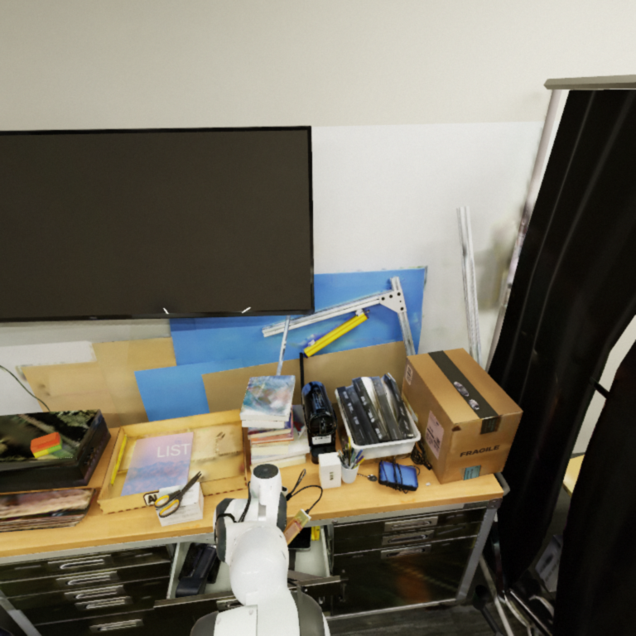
Need depth of the spot at pixel (372, 542) from the camera.
[A] 0.88 m
[B] 1.46 m
[B]

Need depth of the wooden tray at (224, 436) from the camera.
[A] 0.35 m
[B] 0.76 m
[C] 1.63 m
[C]

Need depth of the large cardboard box at (458, 402) from the camera.
[A] 1.35 m
[B] 2.69 m
[A]

Need depth of the spot at pixel (74, 127) from the camera.
[A] 0.70 m
[B] 2.75 m
[C] 5.44 m
[D] 1.39 m
[D]

Need depth of the slim black carton at (353, 419) from the camera.
[A] 0.96 m
[B] 1.49 m
[B]

